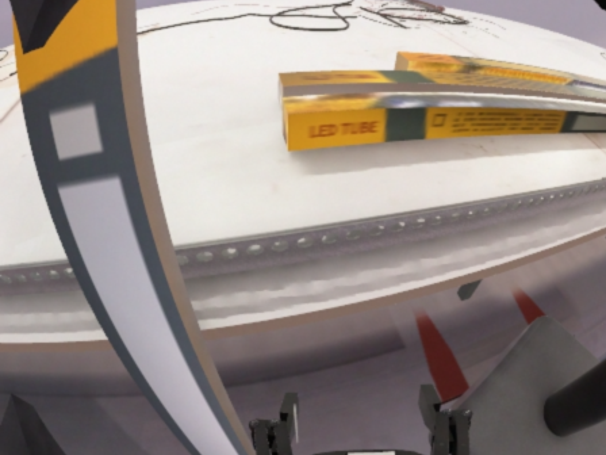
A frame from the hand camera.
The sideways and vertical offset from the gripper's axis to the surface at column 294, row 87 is 7 centimetres left and 24 centimetres up.
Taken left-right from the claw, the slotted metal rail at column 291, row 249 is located 5 centimetres left.
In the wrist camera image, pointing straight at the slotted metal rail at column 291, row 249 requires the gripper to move up.
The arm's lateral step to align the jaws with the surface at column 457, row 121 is 14 centimetres right.
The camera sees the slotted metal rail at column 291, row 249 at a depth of 26 centimetres.
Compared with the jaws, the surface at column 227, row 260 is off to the left.
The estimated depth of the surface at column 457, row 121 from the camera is 43 centimetres.
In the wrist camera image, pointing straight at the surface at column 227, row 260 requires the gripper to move up.
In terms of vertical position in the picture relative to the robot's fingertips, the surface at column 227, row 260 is further up.
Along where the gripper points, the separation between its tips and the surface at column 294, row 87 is 27 centimetres.
